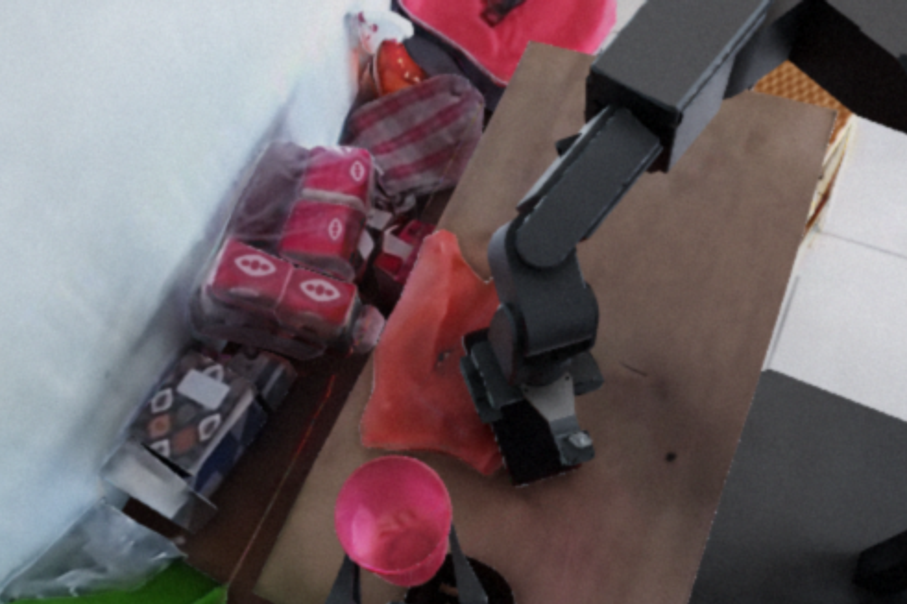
Prompt: Is the small patterned box seen at (178, 436)'s width bigger than 6.5 cm?
[A] No
[B] Yes
Response: [B] Yes

Prompt: Is the tall pink plastic cup seen at (383, 538)'s width bigger than 15 cm?
[A] No
[B] Yes
Response: [A] No

Prompt: Please compare the small patterned box seen at (178, 436) and the tall pink plastic cup seen at (383, 538) and say which is nearer to the camera.
[A] the tall pink plastic cup
[B] the small patterned box
Response: [A] the tall pink plastic cup

